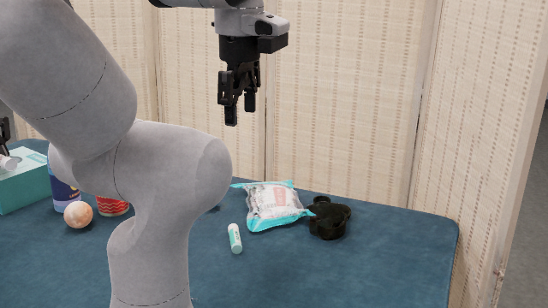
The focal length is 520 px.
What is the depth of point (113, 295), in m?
0.733
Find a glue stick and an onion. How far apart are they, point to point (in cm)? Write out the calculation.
Glue stick: at (235, 233), depth: about 115.0 cm
Onion: at (76, 209), depth: about 117.6 cm
Difference across the image: about 36.8 cm
Depth difference = 117.6 - 115.0 = 2.6 cm
Straight-line distance = sqrt(difference across the image^2 + depth difference^2) = sqrt(36.8^2 + 2.6^2) = 36.9 cm
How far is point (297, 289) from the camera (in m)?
1.009
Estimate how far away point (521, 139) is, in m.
0.971
